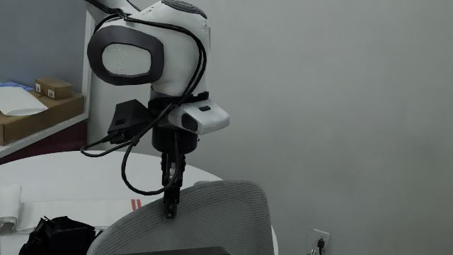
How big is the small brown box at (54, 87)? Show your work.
Actual span ≈ 16.0 cm
Edge pixels: (34, 79), (72, 96)
Span in pixels = √((72 - 34)² + (96 - 79)²) = 42 px
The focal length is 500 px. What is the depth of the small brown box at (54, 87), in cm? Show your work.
Distance from the camera = focal length · actual span / span in pixels = 500 · 16.0 / 42 = 190.5 cm
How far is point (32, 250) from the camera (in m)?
1.083
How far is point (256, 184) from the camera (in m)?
0.984
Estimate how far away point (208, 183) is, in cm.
92.0
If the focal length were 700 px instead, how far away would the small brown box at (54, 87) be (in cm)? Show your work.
Distance from the camera = focal length · actual span / span in pixels = 700 · 16.0 / 42 = 266.7 cm
